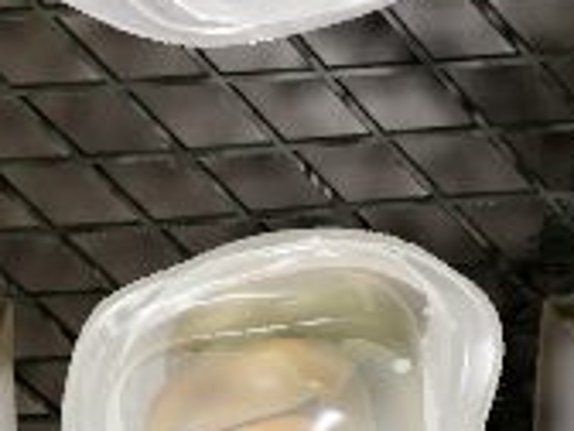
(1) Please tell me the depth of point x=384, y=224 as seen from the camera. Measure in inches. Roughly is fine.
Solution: Along the camera's viewing axis, point x=384, y=224 is 7 inches out.
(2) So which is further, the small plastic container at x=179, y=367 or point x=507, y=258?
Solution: Of the small plastic container at x=179, y=367 and point x=507, y=258, the more distant from the viewpoint is point x=507, y=258.
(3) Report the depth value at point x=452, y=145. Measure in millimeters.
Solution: The estimated depth of point x=452, y=145 from the camera is 171 millimeters.
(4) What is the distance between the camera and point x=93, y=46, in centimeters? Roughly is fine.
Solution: The depth of point x=93, y=46 is 16 centimeters.
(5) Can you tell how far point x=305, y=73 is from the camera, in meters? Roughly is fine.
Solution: In camera coordinates, point x=305, y=73 has a depth of 0.16 meters.
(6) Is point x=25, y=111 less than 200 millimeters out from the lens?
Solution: Yes.
